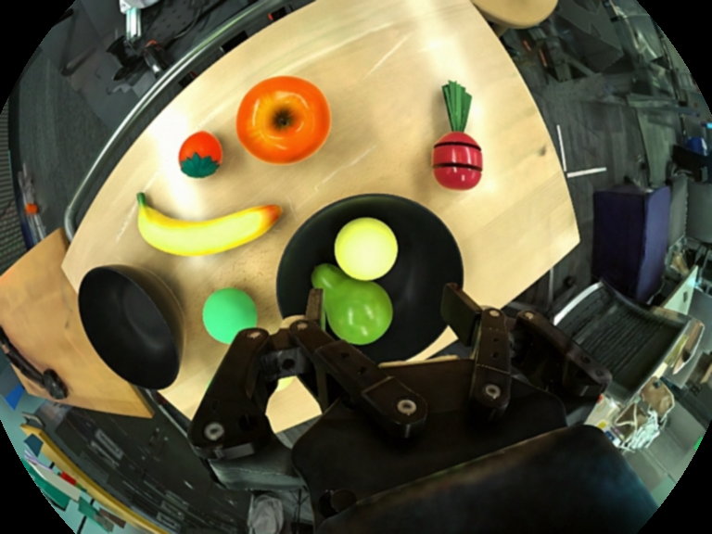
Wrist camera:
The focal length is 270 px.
Q: Answer this for the image: the spot at pixel (204, 379) closer to the camera than the yellow-green ball near (359, 247)? Write 1 for yes and 0 for no.
A: 0
Q: How much distance separates the camera from the red toy strawberry near (197, 155) (mm)? Number only.
A: 195
Q: Is the toy vegetable near (453, 91) located more distant from the camera compared to the black bowl near (139, 310)? Write 1 for yes and 0 for no.
A: 0
Q: What depth does the camera see the spot at pixel (311, 427) at (mm)? Number only.
A: 61
Q: Compute the norm of the vector from the orange-red toy apple near (274, 138) to the green ball near (232, 311). Give it in mm. Number only.
A: 164
Q: Camera distance of the orange-red toy apple near (274, 138) (mm)? Number only.
A: 167
Q: How far does the green ball near (232, 311) lie from the point of view of this shot (mm)? Number only.
A: 238
Q: Which one's nearer, the spot at pixel (529, 331) or the spot at pixel (298, 45)?
A: spot at pixel (529, 331)
